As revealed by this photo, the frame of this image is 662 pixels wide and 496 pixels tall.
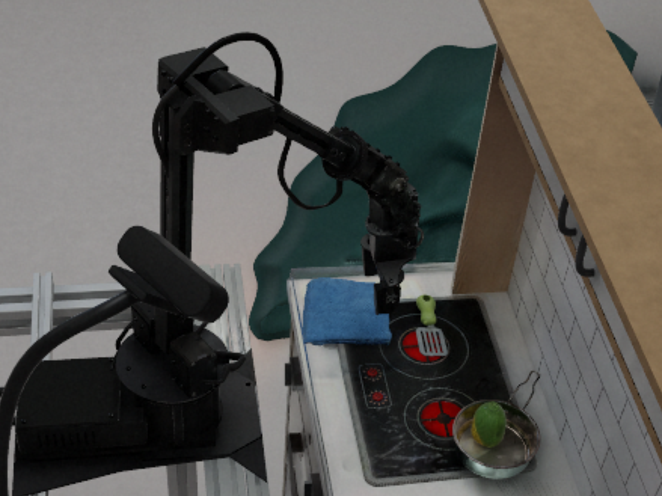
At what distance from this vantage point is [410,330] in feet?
4.411

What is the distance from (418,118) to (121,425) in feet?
4.727

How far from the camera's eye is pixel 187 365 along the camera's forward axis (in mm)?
1041

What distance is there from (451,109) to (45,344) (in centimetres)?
175.8

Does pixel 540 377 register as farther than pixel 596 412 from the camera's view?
Yes

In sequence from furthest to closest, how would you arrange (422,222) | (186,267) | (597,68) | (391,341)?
(422,222)
(391,341)
(597,68)
(186,267)

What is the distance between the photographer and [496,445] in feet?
3.994

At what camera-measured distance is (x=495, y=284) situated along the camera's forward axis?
4.595 feet

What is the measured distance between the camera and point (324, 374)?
128.9 cm

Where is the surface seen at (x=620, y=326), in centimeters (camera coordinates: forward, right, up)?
(89.1, 23.4, -6.3)

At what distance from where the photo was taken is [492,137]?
124.7cm

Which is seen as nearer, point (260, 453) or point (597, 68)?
point (597, 68)

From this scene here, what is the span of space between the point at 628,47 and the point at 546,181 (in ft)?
6.190

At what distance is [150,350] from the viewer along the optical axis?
110.3 cm

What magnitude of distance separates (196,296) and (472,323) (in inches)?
24.99

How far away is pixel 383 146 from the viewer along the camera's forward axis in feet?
7.596

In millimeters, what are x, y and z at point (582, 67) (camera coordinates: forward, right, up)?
(1028, 231, 166)
